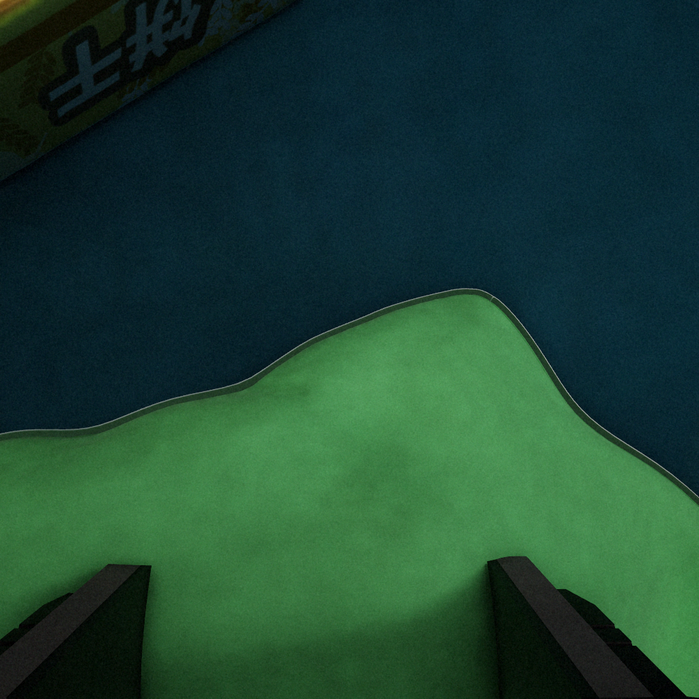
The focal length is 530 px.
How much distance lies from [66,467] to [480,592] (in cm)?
7.0

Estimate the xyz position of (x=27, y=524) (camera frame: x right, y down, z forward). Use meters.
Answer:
(-0.050, 0.027, 0.083)

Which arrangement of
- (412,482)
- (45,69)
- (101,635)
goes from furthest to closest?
(45,69) → (412,482) → (101,635)

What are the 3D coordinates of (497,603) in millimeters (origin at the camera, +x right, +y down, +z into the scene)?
(21, 35, 74)

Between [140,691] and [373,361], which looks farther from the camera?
[373,361]

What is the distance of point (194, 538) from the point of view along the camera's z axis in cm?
8.0

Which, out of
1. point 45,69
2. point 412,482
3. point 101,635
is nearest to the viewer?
point 101,635

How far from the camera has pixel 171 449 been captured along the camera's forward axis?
0.296ft

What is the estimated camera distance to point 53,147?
0.126 m

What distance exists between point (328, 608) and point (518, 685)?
0.085 ft

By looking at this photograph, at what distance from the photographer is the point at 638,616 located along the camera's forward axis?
0.333 ft

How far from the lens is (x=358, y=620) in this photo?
74 millimetres

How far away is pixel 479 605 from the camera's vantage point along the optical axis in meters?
0.076

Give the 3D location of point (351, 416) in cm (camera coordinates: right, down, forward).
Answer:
(0.0, 1.2, 9.5)

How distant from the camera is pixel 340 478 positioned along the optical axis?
0.276 feet

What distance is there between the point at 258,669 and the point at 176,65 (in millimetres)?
125

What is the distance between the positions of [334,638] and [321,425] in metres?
0.033

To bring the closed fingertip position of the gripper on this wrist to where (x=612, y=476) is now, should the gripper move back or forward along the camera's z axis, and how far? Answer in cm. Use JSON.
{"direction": "forward", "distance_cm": 2.6}

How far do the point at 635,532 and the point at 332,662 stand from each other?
67 mm

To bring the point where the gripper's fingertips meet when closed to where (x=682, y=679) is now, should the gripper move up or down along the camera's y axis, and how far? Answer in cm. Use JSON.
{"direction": "down", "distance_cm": 3.0}

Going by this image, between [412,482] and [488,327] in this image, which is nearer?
[412,482]

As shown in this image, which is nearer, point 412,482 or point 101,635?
point 101,635

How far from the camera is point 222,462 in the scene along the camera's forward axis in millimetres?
87

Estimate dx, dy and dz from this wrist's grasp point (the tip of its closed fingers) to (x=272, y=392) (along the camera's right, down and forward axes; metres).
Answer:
(-0.010, -0.034, 0.021)

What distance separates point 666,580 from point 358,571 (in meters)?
0.076

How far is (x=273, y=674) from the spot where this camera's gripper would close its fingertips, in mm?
10

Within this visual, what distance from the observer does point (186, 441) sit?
0.300 feet
